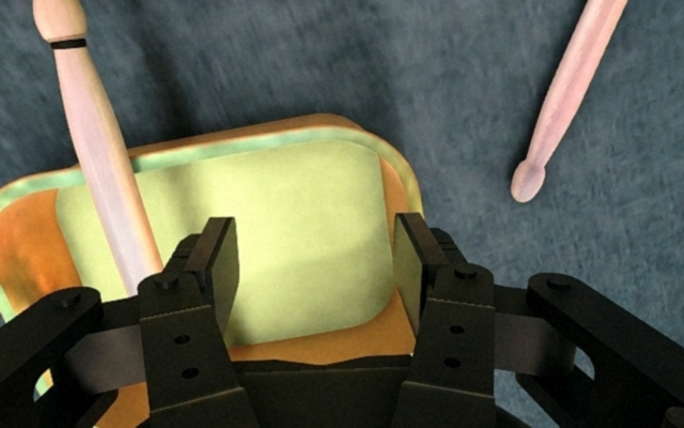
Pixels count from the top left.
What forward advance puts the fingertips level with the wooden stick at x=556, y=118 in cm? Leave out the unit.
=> 8.5
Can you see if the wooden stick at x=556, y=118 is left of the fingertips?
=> no
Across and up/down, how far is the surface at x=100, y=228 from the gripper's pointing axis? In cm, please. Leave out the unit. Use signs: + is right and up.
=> -10.0, -2.9
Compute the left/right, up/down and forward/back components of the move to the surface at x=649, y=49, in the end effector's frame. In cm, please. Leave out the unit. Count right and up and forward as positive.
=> +15.2, +4.9, +9.9
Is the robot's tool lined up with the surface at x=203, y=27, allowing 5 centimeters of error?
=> no
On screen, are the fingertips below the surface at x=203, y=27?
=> yes
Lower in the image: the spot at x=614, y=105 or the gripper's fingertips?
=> the gripper's fingertips
